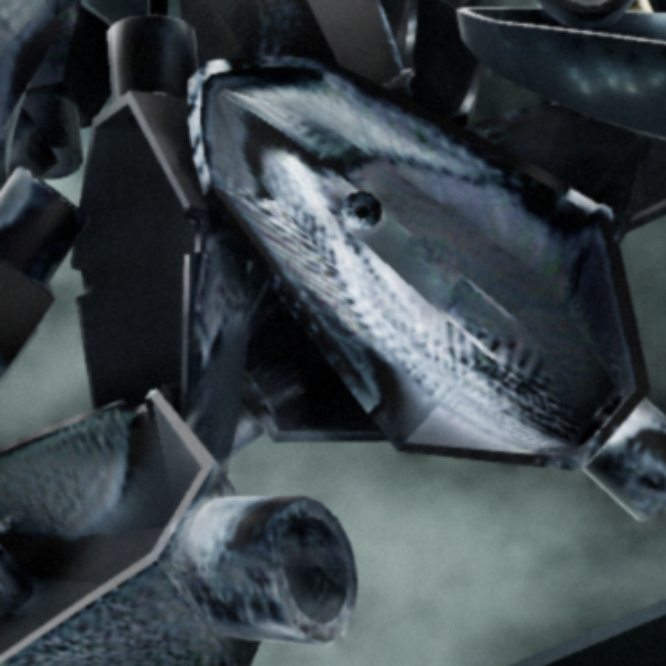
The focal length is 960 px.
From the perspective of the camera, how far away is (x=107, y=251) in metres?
0.180

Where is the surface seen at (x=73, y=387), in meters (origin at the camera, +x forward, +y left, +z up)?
(0.188, 0.051, -0.011)

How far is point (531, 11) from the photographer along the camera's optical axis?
0.574ft

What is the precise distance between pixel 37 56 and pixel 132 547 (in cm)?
8.7

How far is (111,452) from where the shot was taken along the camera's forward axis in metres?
0.151

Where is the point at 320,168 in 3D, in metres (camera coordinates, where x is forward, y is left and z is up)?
(0.157, 0.002, 0.027)

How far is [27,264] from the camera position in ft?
0.528

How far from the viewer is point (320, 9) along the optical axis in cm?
18.6

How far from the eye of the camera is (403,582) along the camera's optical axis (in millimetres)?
156

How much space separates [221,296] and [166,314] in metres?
0.029

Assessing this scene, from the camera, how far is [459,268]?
16.0 cm

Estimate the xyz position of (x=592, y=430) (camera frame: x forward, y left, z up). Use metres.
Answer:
(0.157, -0.043, -0.016)

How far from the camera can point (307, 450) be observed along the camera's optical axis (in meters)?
0.173

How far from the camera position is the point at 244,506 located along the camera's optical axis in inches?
4.36
